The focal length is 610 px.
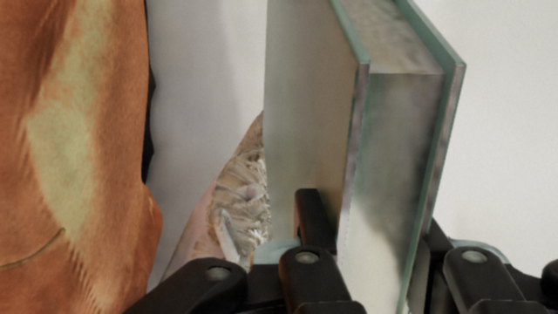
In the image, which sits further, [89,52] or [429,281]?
[89,52]

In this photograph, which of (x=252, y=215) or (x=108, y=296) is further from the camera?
(x=252, y=215)

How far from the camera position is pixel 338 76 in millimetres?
134

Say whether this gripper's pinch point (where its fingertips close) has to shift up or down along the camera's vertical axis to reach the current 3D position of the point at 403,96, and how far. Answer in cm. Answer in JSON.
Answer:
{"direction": "up", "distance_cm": 3.0}

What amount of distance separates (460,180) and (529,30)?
25.9 centimetres

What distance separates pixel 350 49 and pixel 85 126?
0.147 metres

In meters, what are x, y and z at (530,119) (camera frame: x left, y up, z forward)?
(-0.379, 0.057, 0.915)

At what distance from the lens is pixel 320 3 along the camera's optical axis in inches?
6.22

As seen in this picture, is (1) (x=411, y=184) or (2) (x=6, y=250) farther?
(2) (x=6, y=250)

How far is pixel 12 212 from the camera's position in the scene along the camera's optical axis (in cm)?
20.8

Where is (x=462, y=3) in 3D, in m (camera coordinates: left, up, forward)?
(-0.281, 0.236, 0.931)

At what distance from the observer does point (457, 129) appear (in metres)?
0.908

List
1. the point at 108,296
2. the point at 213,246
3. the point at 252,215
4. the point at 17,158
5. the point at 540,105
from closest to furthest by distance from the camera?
the point at 17,158 < the point at 108,296 < the point at 213,246 < the point at 252,215 < the point at 540,105

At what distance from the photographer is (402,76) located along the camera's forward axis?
12.2 centimetres

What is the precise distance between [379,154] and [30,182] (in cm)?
13.5

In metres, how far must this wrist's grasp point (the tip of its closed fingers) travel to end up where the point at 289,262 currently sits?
0.053

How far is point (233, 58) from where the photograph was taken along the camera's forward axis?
2.971ft

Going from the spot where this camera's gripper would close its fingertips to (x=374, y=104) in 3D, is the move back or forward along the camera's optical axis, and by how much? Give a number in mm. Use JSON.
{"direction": "back", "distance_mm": 47}

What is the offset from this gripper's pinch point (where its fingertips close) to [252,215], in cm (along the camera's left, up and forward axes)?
(3.9, -2.2, 24.6)

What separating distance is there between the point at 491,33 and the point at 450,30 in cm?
6.3

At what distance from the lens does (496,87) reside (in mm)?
918

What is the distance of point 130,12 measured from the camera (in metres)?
0.299

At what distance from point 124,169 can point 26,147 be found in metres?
0.096

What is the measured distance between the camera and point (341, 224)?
13.7cm

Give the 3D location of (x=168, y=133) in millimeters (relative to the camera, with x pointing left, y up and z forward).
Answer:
(161, 35, 889)

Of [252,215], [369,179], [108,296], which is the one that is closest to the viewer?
[369,179]

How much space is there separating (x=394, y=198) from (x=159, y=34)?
2.678 feet
